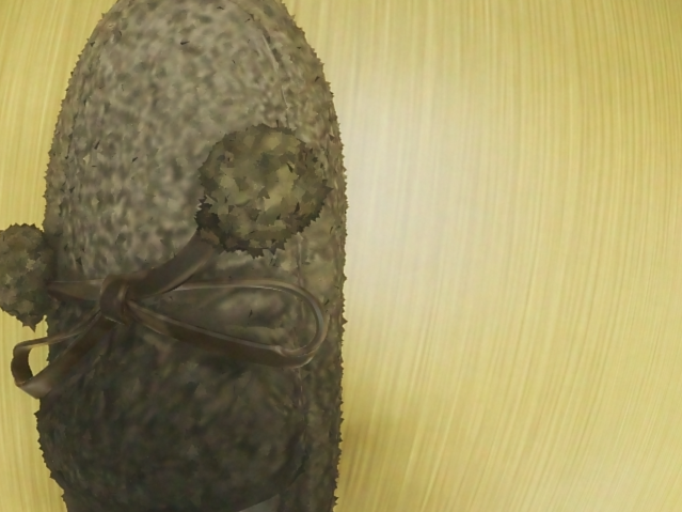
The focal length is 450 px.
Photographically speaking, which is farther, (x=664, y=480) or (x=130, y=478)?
(x=664, y=480)

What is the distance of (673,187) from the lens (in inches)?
7.42

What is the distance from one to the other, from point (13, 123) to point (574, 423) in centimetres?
28.1

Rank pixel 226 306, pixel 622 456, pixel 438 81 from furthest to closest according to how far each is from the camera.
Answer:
pixel 622 456 → pixel 438 81 → pixel 226 306

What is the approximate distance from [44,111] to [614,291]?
25.6 cm

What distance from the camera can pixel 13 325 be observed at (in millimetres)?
145

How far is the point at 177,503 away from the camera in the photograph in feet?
0.222

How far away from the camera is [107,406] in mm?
69

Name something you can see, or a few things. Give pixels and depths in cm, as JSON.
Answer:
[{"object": "brown fuzzy shoe", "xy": [174, 216], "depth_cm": 8.7}]

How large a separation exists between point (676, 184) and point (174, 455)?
24.6 centimetres

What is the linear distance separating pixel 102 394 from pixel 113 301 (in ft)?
0.059

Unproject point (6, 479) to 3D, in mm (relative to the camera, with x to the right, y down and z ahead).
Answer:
(-150, 107, 149)

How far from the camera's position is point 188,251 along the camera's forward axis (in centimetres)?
8.1

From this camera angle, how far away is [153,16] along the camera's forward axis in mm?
93

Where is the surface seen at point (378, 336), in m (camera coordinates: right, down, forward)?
(0.014, 0.030, 0.169)

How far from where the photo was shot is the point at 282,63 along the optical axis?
0.341 feet

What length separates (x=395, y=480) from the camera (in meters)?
0.176

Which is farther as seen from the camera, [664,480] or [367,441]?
[664,480]
